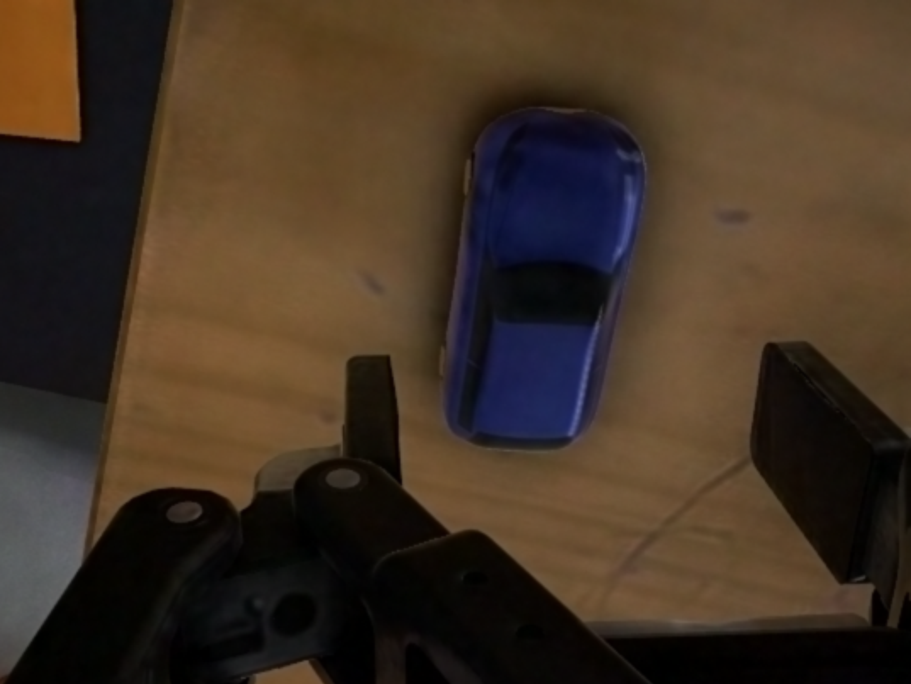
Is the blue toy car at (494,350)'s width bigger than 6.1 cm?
No
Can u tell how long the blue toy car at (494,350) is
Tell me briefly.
Around 6.7 cm long.
